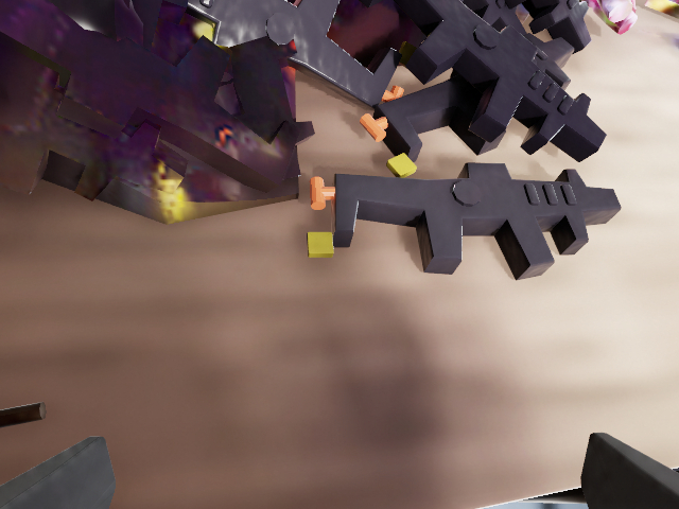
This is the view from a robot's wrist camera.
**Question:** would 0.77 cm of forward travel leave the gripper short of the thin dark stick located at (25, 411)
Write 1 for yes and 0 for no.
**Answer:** 1

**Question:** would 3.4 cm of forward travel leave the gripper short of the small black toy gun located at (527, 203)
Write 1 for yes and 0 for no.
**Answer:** 1

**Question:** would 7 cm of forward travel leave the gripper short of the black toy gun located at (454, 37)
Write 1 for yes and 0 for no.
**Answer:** 1

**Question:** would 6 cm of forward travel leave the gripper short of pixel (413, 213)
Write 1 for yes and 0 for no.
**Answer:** 1

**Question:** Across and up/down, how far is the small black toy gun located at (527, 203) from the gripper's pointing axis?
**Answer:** right: 6.1 cm; up: 3.1 cm

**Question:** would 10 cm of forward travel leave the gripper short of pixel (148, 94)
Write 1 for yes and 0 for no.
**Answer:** 0

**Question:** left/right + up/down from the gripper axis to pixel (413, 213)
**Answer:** right: 2.1 cm; up: 2.9 cm

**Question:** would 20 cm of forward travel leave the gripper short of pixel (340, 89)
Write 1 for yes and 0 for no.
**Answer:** 0

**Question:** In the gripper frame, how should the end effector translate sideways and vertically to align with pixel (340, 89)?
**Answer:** left: 0.3 cm; up: 6.6 cm

